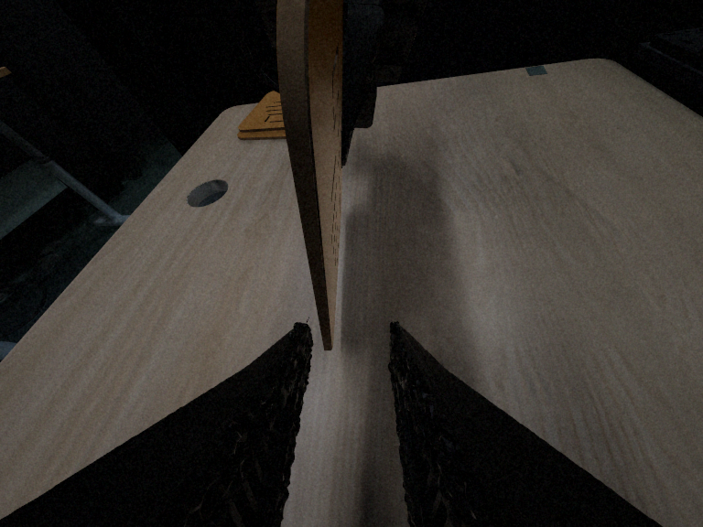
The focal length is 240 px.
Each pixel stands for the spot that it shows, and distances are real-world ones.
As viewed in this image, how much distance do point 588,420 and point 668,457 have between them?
1.13 inches

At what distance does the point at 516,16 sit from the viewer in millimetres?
900

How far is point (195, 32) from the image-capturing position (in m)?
1.09

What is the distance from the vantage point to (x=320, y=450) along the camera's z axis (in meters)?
0.13

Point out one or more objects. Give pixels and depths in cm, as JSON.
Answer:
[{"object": "wooden slotted board", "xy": [299, 99], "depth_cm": 3.6}]

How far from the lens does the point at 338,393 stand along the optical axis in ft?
0.46

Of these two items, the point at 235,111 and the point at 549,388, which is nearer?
the point at 549,388

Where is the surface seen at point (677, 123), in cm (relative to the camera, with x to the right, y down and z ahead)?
(31.8, -13.7, 23.7)

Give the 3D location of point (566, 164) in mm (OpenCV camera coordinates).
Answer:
(200, -92, 226)

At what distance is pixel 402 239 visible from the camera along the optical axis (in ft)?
0.66

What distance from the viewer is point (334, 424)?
0.13m

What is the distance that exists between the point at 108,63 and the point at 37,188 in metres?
0.68

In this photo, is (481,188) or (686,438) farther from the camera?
(481,188)

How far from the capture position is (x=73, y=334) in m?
0.19

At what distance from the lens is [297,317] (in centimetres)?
17.4

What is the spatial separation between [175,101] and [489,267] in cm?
165.8

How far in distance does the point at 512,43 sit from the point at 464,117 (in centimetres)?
108.3

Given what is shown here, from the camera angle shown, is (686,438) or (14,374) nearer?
(686,438)
